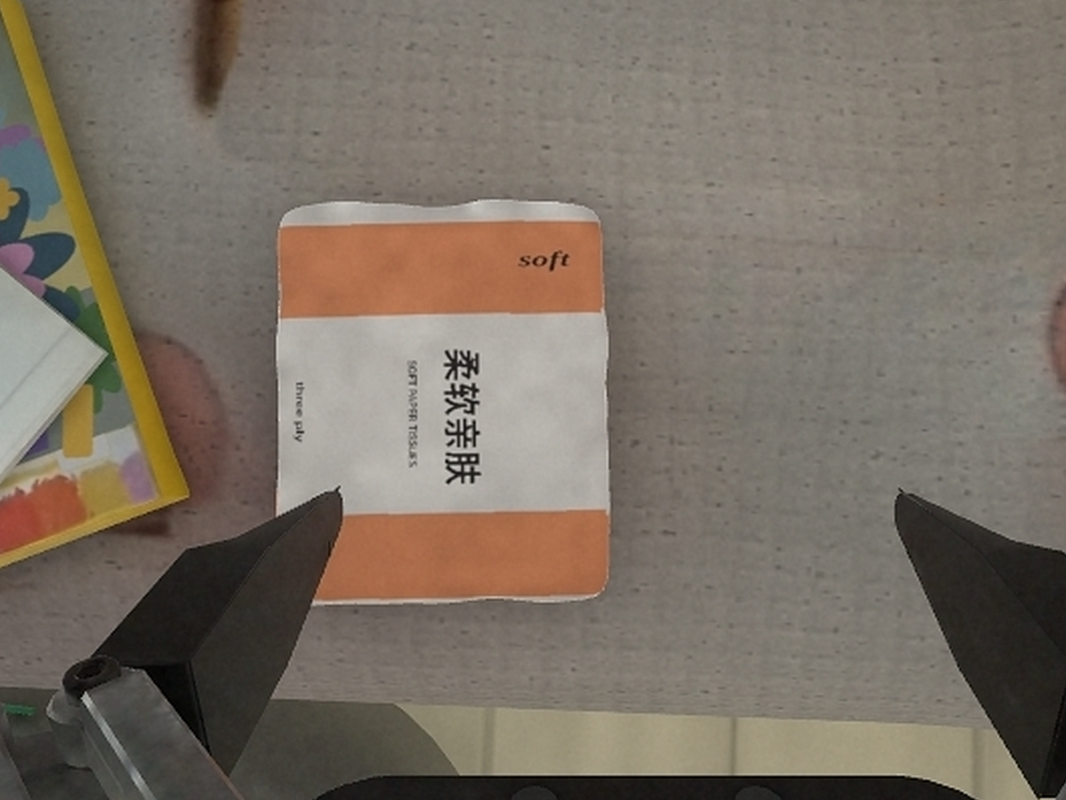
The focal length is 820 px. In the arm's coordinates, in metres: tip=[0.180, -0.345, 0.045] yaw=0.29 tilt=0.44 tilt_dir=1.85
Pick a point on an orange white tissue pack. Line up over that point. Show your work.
Orange white tissue pack: at (395, 317)
Going straight down, the gripper lands at: (608, 473)
Error right in the picture ≈ -0.057 m
Error up in the picture ≈ 0.041 m
Picture right, in the arm's axes = (cos(yaw), sin(yaw)) = (cos(0.29), sin(0.29)) = (0.958, 0.286)
Picture up, in the arm's axes = (-sin(yaw), cos(yaw)) = (-0.286, 0.958)
Move = error right · picture right + error up · picture up = -0.057 · (0.958, 0.286) + 0.041 · (-0.286, 0.958) = (-0.066, 0.023) m
Goal = tip + move = (0.180, -0.345) + (-0.066, 0.023) = (0.114, -0.322) m
Distance to move = √((-0.066)² + 0.023²) = 0.070 m
Lined up before moving (within 0.02 m)? 0.070 ≥ 0.02, so no
